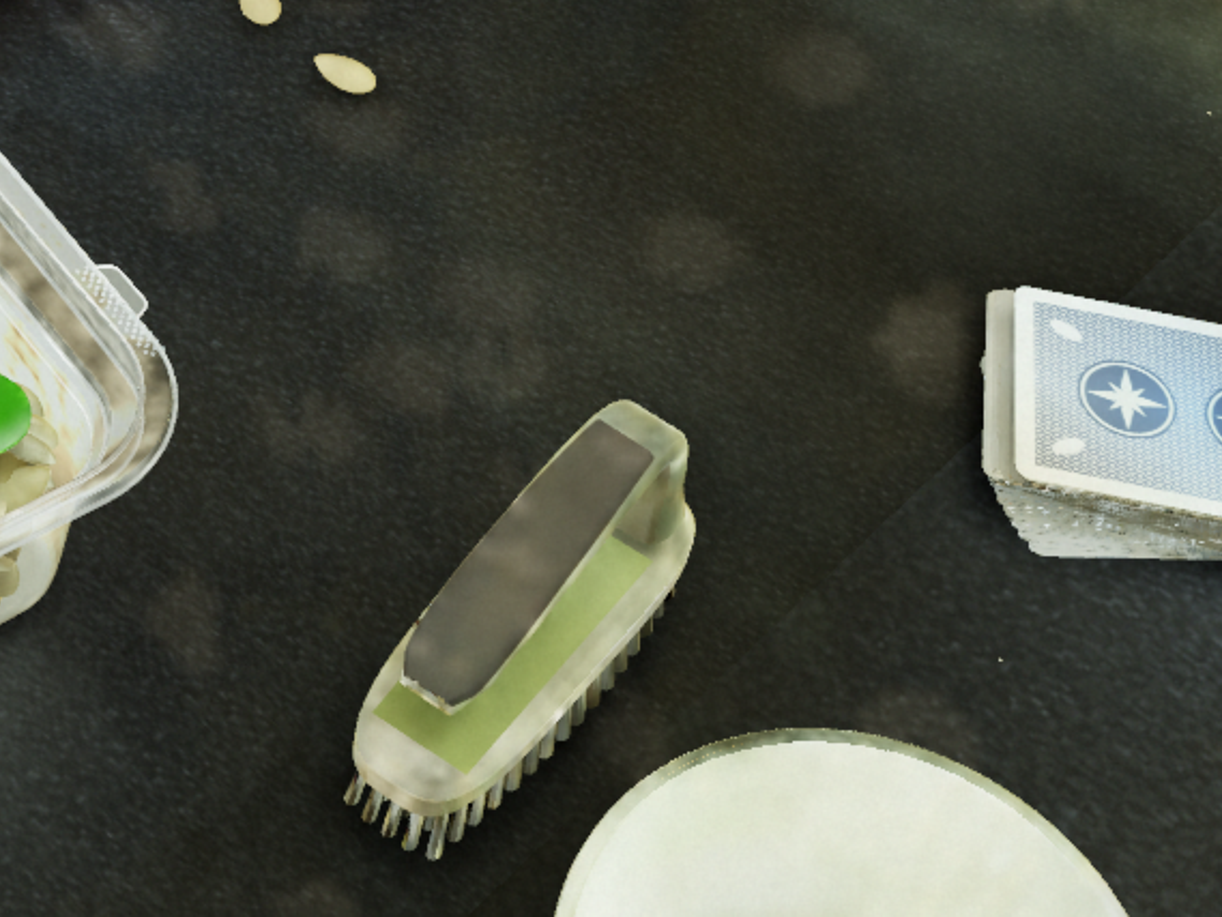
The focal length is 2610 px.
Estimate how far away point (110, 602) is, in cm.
58.9
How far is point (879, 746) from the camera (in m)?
0.507
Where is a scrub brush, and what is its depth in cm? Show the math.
Pixel: (561, 628)
Endpoints: (386, 813), (684, 440)
Apparent span = √((684 - 386)² + (813 - 440)²) = 477 px
Physical span ≈ 10.1 cm
Depth = focal length · physical span / apparent span = 2610 · 10.1 / 477 = 55.3 cm
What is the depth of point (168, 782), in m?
0.561
